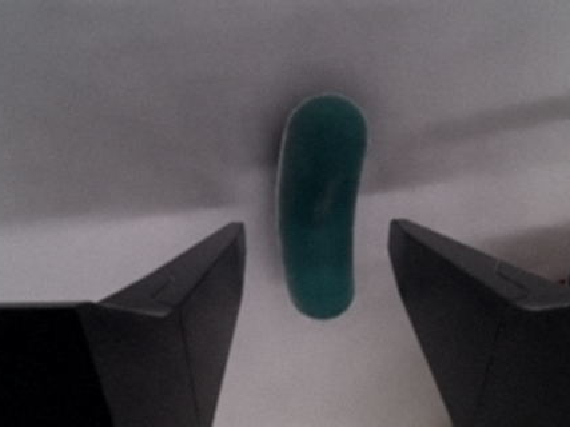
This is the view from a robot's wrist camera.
camera to pixel (551, 183) distance pls
(Unit: centimeters) Just the number.

13.6

camera to pixel (166, 144) distance pls
(Unit: centimeters) Just the number.

11.5

camera to the green toy cucumber at pixel (322, 220) distance pls
(Unit: centimeters) Just the number.

10.2

